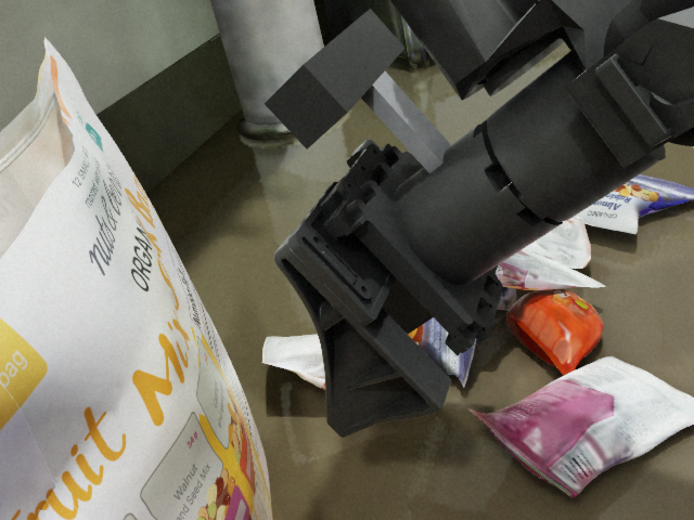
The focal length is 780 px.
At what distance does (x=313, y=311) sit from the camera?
0.34 m

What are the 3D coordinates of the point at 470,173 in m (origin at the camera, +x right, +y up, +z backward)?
(0.052, 0.036, -0.326)

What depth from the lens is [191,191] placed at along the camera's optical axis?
91.3cm

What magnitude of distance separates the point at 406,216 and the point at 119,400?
151 millimetres

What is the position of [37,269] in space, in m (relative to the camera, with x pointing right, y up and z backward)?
(-0.094, -0.003, -0.237)

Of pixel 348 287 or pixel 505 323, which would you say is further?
pixel 505 323

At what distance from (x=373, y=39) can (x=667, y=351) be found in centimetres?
29.8

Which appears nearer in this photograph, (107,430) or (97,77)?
(107,430)

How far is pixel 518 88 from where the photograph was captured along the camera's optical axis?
0.99m

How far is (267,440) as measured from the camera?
0.51 m

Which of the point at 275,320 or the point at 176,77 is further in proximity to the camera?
the point at 176,77

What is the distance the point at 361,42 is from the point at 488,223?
0.324ft

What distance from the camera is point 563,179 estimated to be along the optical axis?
0.31 metres

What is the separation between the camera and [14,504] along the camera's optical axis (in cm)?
22.8

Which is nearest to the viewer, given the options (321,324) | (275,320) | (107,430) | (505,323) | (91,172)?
(107,430)

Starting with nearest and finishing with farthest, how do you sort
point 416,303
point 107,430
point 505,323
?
point 107,430 < point 416,303 < point 505,323

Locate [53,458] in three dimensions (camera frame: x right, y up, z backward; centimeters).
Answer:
(-9.0, -6.1, -23.8)

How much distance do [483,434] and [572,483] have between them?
79mm

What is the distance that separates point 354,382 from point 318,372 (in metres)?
0.14

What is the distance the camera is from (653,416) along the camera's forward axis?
44.1 centimetres

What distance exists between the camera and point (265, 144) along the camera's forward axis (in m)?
1.00

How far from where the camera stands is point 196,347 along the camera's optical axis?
31.3 centimetres

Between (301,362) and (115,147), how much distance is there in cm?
19.1
